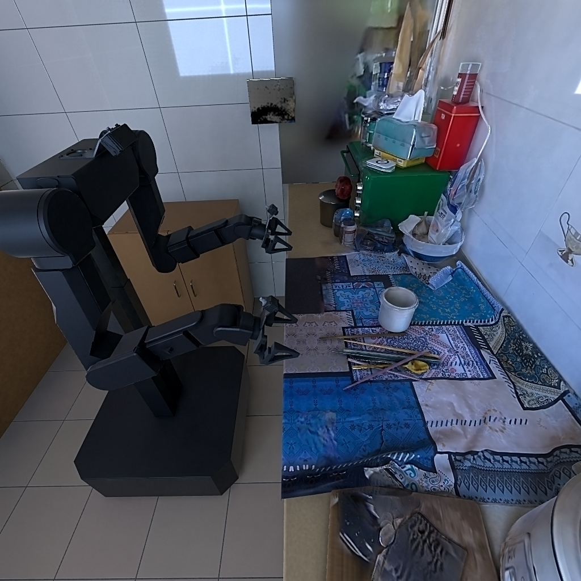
In this picture, how far from the camera is the blue tissue box located at x=400, y=140 in feet?
I'd estimate 3.5ft.
Does the camera see the dark red container located at x=462, y=85 from a shorter distance than pixel x=182, y=226?
Yep.
Of pixel x=185, y=270 and the red tin box located at x=455, y=150, which has the smaller depth?
The nearer one is the red tin box located at x=455, y=150.
